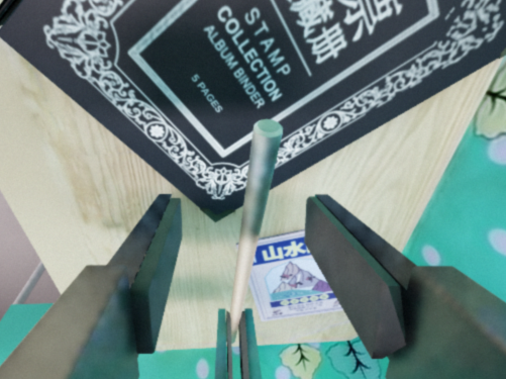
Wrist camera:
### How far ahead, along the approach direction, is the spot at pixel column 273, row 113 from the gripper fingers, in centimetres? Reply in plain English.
The forward distance from the fingertips along the gripper's pointing direction to the spot at pixel column 273, row 113 is 16.1cm.

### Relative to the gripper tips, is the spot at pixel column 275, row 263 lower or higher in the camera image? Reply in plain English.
In the camera image, the spot at pixel column 275, row 263 appears lower than the gripper tips.

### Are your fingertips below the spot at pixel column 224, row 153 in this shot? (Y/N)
Y.

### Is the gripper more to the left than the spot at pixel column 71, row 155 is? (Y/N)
N

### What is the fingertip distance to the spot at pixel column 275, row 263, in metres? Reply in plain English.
Right now, the spot at pixel column 275, row 263 is 0.330m from the gripper tips.

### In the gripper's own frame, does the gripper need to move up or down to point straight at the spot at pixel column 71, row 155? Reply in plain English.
In the tool frame, pointing straight at the spot at pixel column 71, row 155 requires the gripper to move down.

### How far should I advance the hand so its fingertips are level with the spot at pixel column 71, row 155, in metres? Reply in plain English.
The remaining forward travel before the fingers are even with the spot at pixel column 71, row 155 is 0.206m.

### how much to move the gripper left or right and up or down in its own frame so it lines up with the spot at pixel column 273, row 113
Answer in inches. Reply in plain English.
In the tool frame, pointing the fingers straight at the spot at pixel column 273, row 113 calls for a shift of 1.6in to the right and 0.8in up.

